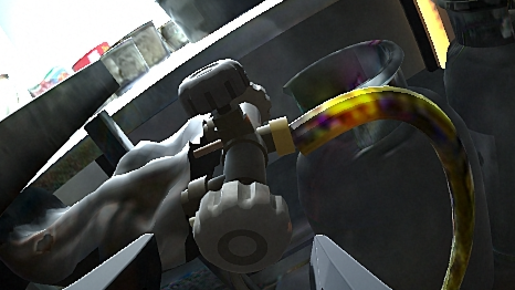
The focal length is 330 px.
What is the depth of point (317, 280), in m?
0.079
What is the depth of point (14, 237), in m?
0.147
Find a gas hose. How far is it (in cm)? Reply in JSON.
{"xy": [435, 121], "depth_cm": 13.0}
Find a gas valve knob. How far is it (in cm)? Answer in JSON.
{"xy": [244, 217], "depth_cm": 8.4}
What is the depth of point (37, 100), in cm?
21.5
